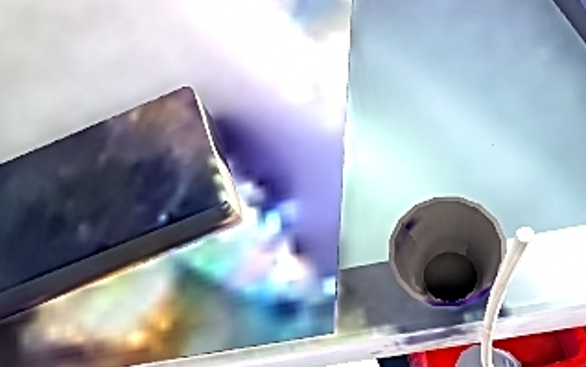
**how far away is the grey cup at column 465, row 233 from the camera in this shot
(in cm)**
The grey cup at column 465, row 233 has a depth from the camera of 35.9 cm.

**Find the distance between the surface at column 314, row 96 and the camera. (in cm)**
The camera is separated from the surface at column 314, row 96 by 42.3 cm.

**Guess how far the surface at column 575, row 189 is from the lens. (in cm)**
The surface at column 575, row 189 lies at roughly 38.1 cm from the camera.

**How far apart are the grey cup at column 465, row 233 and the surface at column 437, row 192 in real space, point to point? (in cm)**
The distance of the grey cup at column 465, row 233 from the surface at column 437, row 192 is about 4.0 cm.

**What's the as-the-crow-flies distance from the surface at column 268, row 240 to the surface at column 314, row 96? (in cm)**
A string stretched from the surface at column 268, row 240 to the surface at column 314, row 96 would measure 8.0 cm.

